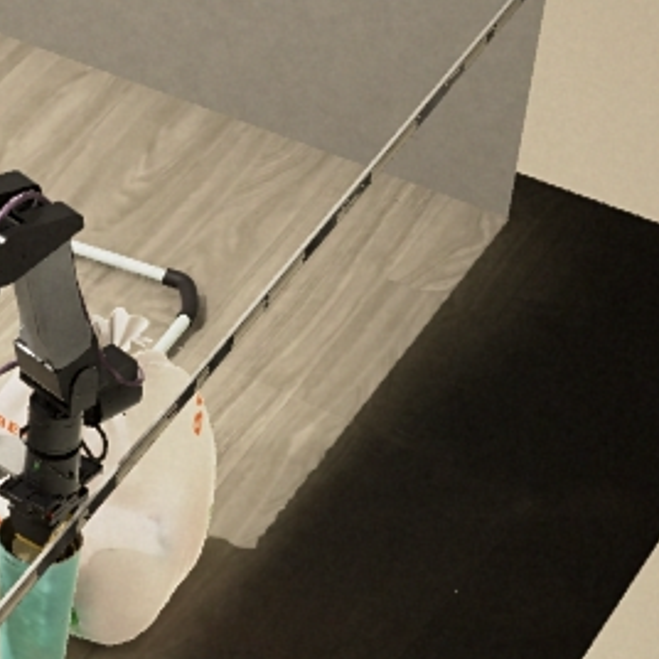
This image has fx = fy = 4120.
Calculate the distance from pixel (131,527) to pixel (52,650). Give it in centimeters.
16
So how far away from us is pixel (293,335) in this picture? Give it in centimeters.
502
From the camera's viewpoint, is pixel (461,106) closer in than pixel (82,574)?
nope
